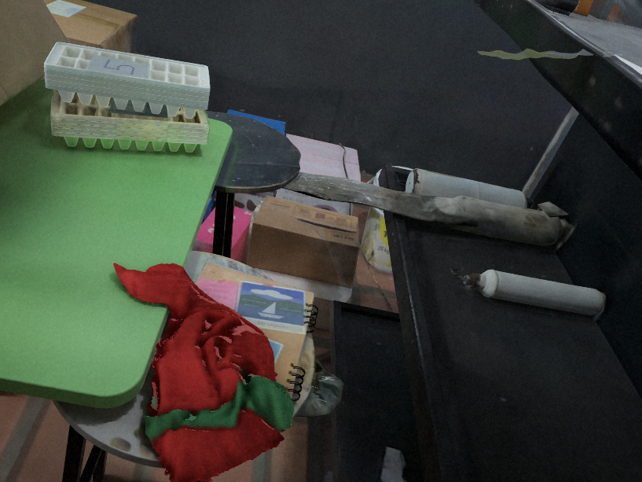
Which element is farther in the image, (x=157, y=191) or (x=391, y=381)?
(x=391, y=381)

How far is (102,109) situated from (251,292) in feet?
1.326

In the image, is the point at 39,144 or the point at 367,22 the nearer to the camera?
the point at 39,144

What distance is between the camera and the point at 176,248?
667 millimetres

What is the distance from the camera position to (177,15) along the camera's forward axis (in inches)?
79.99

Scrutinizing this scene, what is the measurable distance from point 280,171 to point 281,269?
0.598 m

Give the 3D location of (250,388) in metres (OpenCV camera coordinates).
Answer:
(-0.075, 0.156, 0.534)

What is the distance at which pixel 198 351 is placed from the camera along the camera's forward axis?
54.1 centimetres

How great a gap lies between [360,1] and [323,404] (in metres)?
1.833

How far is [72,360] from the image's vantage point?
0.495 m

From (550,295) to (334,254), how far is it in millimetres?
716

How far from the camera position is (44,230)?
628 mm

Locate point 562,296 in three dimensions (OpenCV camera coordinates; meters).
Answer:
(0.400, 0.093, 0.869)

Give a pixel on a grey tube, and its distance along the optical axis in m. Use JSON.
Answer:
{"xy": [497, 288], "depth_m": 0.848}

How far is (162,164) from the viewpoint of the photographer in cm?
81.8

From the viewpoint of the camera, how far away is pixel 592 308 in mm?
883

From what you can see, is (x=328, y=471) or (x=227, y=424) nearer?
(x=227, y=424)

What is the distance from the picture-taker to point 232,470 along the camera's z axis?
1.163 metres
